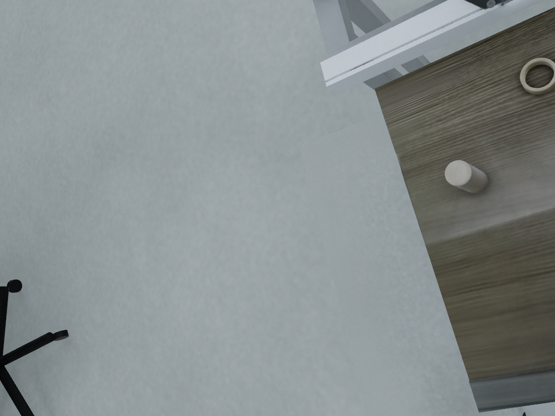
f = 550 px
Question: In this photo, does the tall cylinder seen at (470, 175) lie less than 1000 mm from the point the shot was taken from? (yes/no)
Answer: yes

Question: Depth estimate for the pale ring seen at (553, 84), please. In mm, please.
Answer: 637 mm

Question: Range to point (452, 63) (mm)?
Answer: 713 mm

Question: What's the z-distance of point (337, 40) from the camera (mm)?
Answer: 855 mm

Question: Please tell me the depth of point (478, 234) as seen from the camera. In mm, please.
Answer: 683 mm

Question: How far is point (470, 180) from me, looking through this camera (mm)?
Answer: 612 mm

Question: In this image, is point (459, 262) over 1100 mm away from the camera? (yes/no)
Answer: no

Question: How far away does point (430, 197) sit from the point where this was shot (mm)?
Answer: 717 mm

